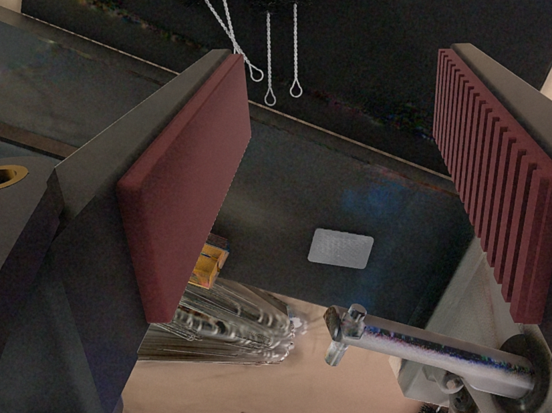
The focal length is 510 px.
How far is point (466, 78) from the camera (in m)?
0.095
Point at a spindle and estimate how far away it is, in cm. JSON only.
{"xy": [502, 375], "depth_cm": 22.7}
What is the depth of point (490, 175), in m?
0.077
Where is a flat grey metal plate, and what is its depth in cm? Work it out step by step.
Location: (333, 250)
Opposite edges: (311, 244), (369, 253)
Size in the image = √((369 − 311)² + (253 − 244)²) = 59 px
Physical size ≈ 3.8 cm
Distance from the camera = focal length × physical size / size in the image = 510 × 3.8 / 59 = 32.8 cm
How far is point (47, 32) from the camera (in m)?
0.269
